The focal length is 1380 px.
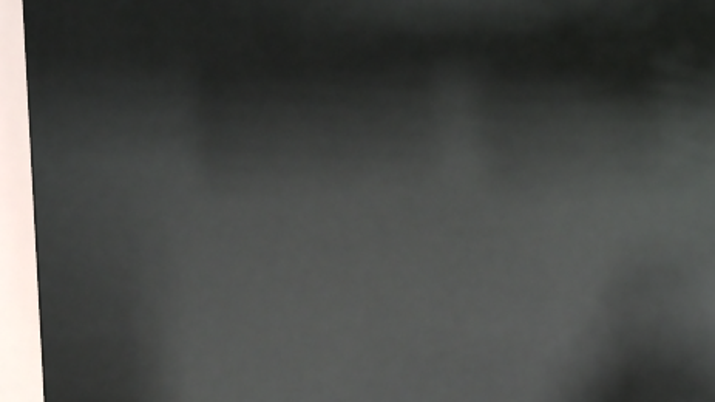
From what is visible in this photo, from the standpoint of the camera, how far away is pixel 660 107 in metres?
0.213

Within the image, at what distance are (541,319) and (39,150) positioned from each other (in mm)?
84

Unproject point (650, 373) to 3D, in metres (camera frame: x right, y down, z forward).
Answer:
(0.047, 0.028, 0.219)

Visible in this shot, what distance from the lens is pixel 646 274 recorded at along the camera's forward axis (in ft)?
0.711

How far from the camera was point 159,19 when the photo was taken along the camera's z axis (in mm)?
218

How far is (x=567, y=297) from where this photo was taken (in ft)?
0.716

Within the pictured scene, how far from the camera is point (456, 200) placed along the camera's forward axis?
21.8cm

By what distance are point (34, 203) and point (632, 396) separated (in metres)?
0.100

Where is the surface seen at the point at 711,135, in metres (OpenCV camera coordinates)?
(0.055, -0.010, 0.213)

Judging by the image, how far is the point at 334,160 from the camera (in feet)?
0.717

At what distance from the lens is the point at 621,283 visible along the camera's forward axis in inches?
8.55

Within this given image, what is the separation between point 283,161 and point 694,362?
0.073m

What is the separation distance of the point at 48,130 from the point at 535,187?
7.8 cm

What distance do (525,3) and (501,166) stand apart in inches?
1.01

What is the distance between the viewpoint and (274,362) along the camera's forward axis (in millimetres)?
223

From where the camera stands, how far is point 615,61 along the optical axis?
21.3 cm

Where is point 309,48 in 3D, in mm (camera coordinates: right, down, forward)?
(-7, -24, 217)
